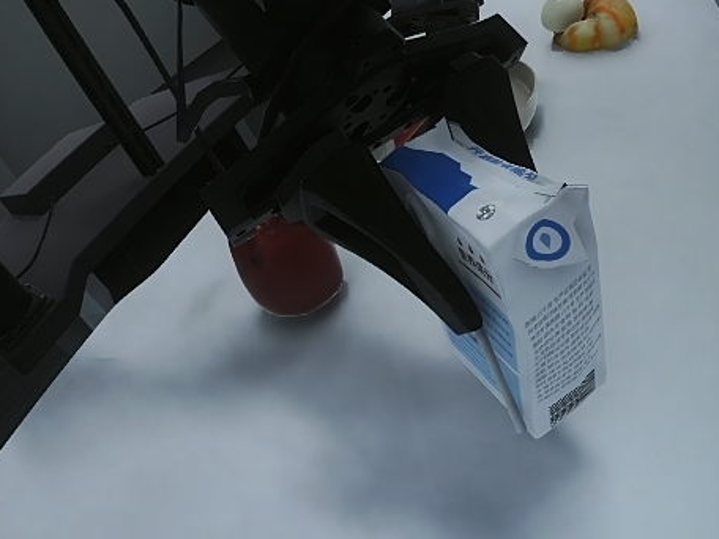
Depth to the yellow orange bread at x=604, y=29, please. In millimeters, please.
463
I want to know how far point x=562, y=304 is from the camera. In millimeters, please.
140
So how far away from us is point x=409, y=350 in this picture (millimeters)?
307
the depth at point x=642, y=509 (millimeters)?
185
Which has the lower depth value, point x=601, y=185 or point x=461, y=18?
point x=601, y=185
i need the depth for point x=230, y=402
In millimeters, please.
328
